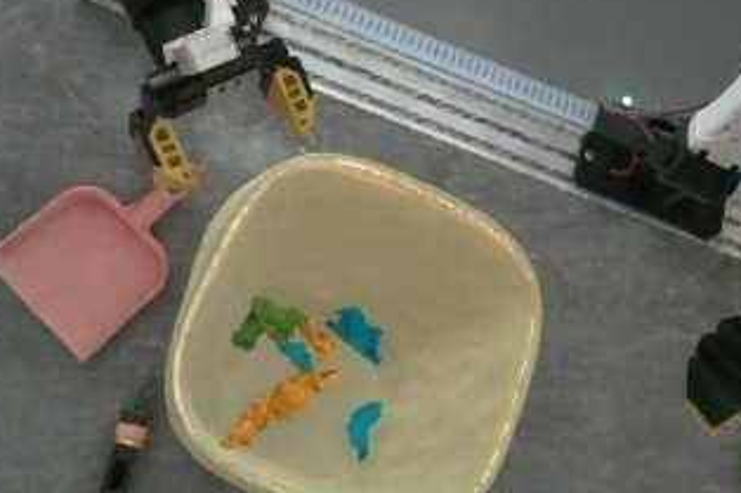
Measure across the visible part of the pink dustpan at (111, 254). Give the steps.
Real size ≈ 13.5 cm
Edge pixels: (56, 196), (152, 297)
Apparent size = √((152 − 56)² + (297 − 196)²) = 139 px
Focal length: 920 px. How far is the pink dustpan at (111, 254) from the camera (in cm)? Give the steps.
Distance from the camera = focal length × real size / apparent size = 920 × 13.5 / 139 = 89.4 cm
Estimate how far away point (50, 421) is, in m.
0.857
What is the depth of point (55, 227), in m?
0.919
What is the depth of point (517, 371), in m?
0.694
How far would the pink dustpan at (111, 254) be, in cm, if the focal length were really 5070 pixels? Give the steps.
Distance from the camera = focal length × real size / apparent size = 5070 × 13.5 / 139 = 492.4 cm
